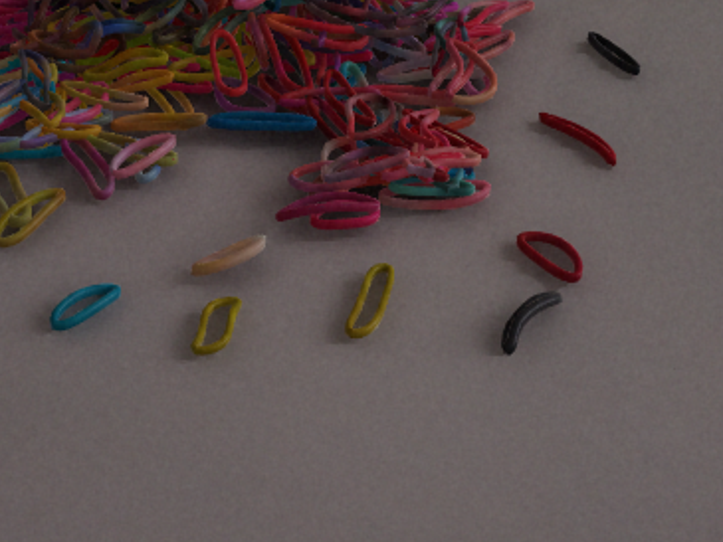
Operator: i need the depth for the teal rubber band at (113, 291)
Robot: Depth: 379 mm.
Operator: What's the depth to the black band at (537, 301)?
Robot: Its depth is about 384 mm.
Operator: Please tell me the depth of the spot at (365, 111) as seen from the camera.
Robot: I'd say 439 mm.
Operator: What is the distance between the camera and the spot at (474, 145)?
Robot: It's roughly 436 mm from the lens.
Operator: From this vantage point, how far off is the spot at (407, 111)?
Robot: Close to 440 mm.
